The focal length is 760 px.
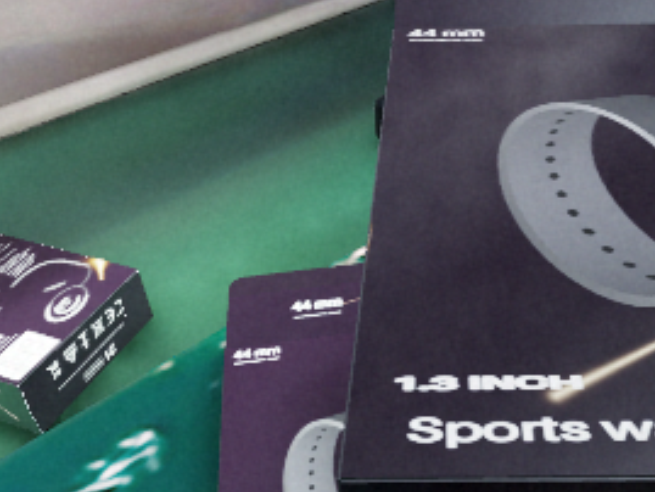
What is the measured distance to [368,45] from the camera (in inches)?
32.56

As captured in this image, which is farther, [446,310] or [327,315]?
[327,315]

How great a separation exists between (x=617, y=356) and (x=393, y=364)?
32 millimetres

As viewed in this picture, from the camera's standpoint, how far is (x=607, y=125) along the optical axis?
0.16 m

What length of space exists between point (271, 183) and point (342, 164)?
6.2 cm

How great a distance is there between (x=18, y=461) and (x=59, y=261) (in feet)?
0.52

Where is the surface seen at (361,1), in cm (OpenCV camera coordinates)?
(4.3, -29.5, 92.3)

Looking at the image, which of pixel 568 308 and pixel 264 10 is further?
pixel 264 10

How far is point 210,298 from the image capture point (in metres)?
0.52

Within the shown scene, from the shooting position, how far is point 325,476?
291 mm

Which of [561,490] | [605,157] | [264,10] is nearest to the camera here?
[561,490]

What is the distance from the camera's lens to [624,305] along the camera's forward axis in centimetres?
11.2

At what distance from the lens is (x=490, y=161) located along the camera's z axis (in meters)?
0.15

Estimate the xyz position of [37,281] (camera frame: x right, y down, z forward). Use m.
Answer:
(-0.172, 0.022, 0.484)

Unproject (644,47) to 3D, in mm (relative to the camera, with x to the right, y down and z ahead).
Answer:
(82, -52, 189)

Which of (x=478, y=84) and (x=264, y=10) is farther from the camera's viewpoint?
(x=264, y=10)

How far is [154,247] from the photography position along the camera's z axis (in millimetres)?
569

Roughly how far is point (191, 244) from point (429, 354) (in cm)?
47.3

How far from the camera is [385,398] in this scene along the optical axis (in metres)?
0.10

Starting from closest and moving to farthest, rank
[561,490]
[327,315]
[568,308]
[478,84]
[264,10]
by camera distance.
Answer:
1. [561,490]
2. [568,308]
3. [478,84]
4. [327,315]
5. [264,10]

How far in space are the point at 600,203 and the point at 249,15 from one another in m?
0.90

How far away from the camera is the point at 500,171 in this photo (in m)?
0.15

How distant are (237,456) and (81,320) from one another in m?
0.18
